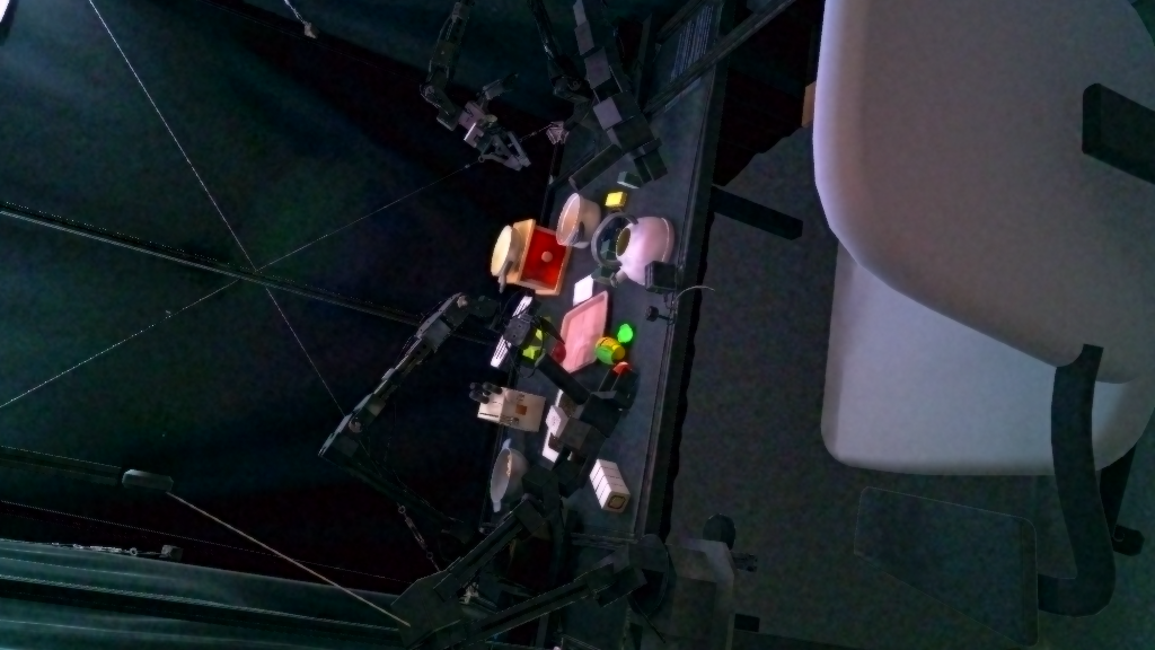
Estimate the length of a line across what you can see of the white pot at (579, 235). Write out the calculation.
True size ≈ 11.0 cm
Edge pixels: (567, 244), (589, 199)
Size in pixels = √((589 − 567)² + (244 − 199)²) = 50 px
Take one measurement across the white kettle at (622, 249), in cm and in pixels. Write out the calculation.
True size ≈ 14.3 cm
Edge pixels: (591, 249), (673, 249)
Size in pixels = 673 − 591 = 82 px
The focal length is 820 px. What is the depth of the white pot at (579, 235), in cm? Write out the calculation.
Depth = focal length × true size ÷ size in pixels = 820 × 11.0 ÷ 50 = 180.4 cm
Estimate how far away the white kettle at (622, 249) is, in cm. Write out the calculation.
Depth = focal length × true size ÷ size in pixels = 820 × 14.3 ÷ 82 = 143.0 cm
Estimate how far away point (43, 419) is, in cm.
161.2
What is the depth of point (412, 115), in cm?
203.8
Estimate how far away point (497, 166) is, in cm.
211.0
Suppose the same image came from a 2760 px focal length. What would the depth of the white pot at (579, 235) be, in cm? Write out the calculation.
Depth = focal length × true size ÷ size in pixels = 2760 × 11.0 ÷ 50 = 607.2 cm
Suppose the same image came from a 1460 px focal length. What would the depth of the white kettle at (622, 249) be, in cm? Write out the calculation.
Depth = focal length × true size ÷ size in pixels = 1460 × 14.3 ÷ 82 = 254.6 cm
